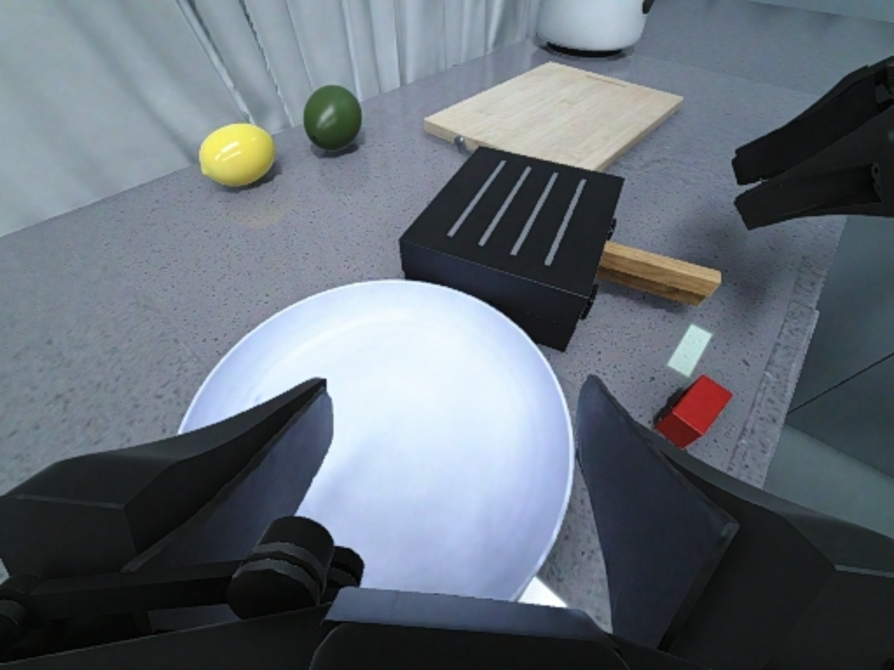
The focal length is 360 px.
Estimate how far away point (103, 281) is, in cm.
31.4
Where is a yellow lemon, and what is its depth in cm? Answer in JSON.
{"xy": [234, 168], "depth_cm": 37.6}
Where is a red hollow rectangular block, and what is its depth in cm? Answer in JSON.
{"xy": [709, 403], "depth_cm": 22.1}
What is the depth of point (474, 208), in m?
0.280
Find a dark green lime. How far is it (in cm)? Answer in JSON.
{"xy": [336, 124], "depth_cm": 41.7}
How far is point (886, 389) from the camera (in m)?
0.864
